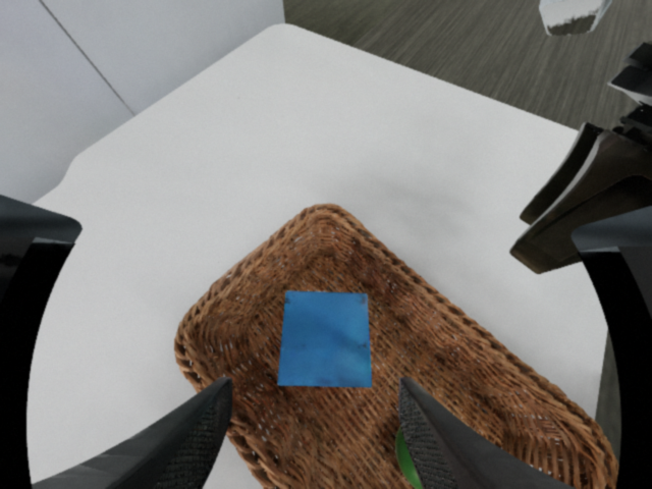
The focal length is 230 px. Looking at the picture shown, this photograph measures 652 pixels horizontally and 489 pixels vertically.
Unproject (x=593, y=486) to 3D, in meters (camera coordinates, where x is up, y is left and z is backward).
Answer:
(-0.153, -0.169, -0.145)

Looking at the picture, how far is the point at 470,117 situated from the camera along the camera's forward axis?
0.385 m

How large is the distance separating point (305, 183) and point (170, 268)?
0.199 meters

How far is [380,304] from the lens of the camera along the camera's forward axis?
0.241m

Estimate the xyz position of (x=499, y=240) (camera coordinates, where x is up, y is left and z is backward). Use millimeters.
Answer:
(5, -220, -291)

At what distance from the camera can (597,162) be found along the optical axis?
0.097 meters

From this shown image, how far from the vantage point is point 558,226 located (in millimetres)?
126

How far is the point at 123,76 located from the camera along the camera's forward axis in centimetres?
34.5

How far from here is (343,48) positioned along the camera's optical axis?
46.6cm

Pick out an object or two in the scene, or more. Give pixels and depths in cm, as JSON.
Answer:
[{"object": "blue cube", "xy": [314, 331], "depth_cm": 13.0}]

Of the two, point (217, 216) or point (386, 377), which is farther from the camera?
point (217, 216)

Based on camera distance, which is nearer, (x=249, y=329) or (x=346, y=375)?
(x=346, y=375)

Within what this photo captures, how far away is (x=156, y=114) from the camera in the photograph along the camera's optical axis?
38.0 cm

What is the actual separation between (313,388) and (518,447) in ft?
0.567

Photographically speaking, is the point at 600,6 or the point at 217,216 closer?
the point at 600,6

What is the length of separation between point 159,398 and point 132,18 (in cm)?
48.7

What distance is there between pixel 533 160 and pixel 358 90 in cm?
30.3

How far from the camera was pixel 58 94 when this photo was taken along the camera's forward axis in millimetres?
300
